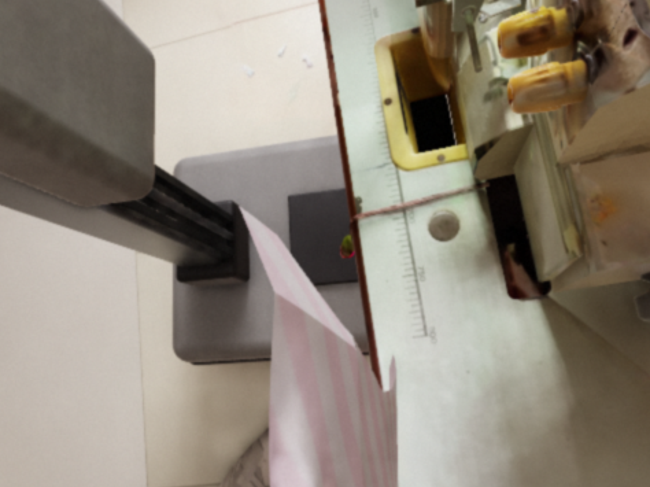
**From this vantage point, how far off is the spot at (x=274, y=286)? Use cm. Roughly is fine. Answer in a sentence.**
It's 12 cm away.

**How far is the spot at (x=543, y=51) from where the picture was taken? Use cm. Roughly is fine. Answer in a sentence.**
It's 24 cm away.

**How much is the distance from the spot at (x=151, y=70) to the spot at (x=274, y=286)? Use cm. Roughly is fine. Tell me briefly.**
Close to 45 cm.

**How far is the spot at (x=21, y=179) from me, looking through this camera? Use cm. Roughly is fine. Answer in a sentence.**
It's 41 cm away.

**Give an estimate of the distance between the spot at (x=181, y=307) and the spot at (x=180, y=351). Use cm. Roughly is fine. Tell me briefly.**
Around 9 cm.

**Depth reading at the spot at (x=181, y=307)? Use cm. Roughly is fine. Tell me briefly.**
Close to 105 cm.

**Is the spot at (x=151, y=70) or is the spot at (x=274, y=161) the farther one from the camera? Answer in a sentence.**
I'd go with the spot at (x=274, y=161).

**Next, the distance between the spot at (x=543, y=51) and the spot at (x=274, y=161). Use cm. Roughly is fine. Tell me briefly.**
Around 86 cm, point to point.

